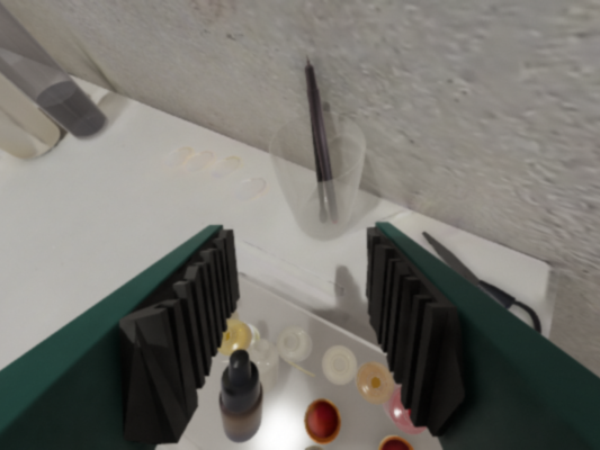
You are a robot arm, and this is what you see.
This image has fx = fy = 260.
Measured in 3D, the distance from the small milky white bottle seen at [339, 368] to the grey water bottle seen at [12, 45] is 467 millimeters.
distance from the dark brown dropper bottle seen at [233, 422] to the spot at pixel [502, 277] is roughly 247 millimeters
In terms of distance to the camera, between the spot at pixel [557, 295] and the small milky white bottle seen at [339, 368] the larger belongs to the spot at pixel [557, 295].
